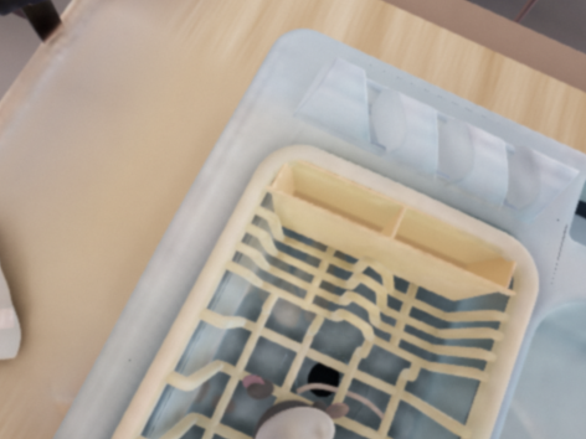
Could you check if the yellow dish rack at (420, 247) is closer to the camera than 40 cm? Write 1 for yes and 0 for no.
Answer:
1
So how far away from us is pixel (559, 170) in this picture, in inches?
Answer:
7 in
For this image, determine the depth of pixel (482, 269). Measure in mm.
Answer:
197 mm
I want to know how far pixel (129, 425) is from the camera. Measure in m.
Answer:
0.16 m
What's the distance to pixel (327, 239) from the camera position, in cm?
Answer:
21 cm
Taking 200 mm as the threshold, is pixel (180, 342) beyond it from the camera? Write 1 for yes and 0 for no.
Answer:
0
